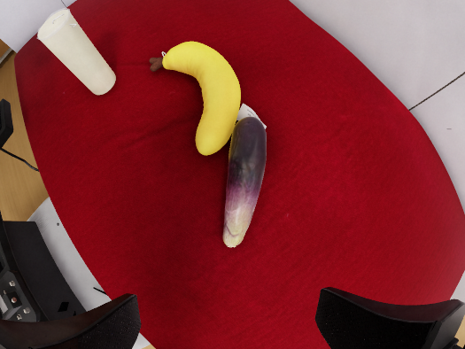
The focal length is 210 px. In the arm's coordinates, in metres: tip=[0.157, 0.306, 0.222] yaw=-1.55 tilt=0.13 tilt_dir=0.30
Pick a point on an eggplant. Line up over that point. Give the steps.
Eggplant: at (251, 131)
Going straight down, the gripper lands at: (225, 250)
Gap right in the picture ≈ 0.029 m
Gap up in the picture ≈ 0.136 m
Picture right, in the arm's axes = (cos(yaw), sin(yaw)) = (cos(-1.55), sin(-1.55)) = (0.021, -1.000)
Picture up, in the arm's axes = (-sin(yaw), cos(yaw)) = (1.000, 0.021)
Move = gap right * picture right + gap up * picture up = 0.029 * (0.021, -1.000) + 0.136 * (1.000, 0.021) = (0.137, -0.026) m
New position = tip + move = (0.157, 0.306) + (0.137, -0.026) = (0.294, 0.280) m
Length of the move = sqrt(0.137^2 + (-0.026)^2) = 0.139 m
Lined up before moving (within 0.02 m)? 0.139 >= 0.02, so no
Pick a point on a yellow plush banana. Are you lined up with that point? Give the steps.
Yellow plush banana: at (221, 85)
Going straight down, the gripper lands at: (225, 250)
Gap right in the picture ≈ -0.004 m
Gap up in the picture ≈ 0.196 m
Picture right, in the arm's axes = (cos(yaw), sin(yaw)) = (cos(-1.55), sin(-1.55)) = (0.021, -1.000)
Picture up, in the arm's axes = (-sin(yaw), cos(yaw)) = (1.000, 0.021)
Move = gap right * picture right + gap up * picture up = -0.004 * (0.021, -1.000) + 0.196 * (1.000, 0.021) = (0.196, 0.008) m
New position = tip + move = (0.157, 0.306) + (0.196, 0.008) = (0.353, 0.314) m
Length of the move = sqrt(0.196^2 + 0.008^2) = 0.196 m
Lined up (within 0.02 m)? 0.196 >= 0.02, so no
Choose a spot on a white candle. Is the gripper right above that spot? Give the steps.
White candle: at (100, 77)
Going straight down, the gripper lands at: (225, 250)
Gap right in the picture ≈ -0.183 m
Gap up in the picture ≈ 0.236 m
Picture right, in the arm's axes = (cos(yaw), sin(yaw)) = (cos(-1.55), sin(-1.55)) = (0.021, -1.000)
Picture up, in the arm's axes = (-sin(yaw), cos(yaw)) = (1.000, 0.021)
Move = gap right * picture right + gap up * picture up = -0.183 * (0.021, -1.000) + 0.236 * (1.000, 0.021) = (0.232, 0.188) m
New position = tip + move = (0.157, 0.306) + (0.232, 0.188) = (0.389, 0.494) m
Length of the move = sqrt(0.232^2 + 0.188^2) = 0.299 m
Lined up (within 0.02 m)? 0.299 >= 0.02, so no
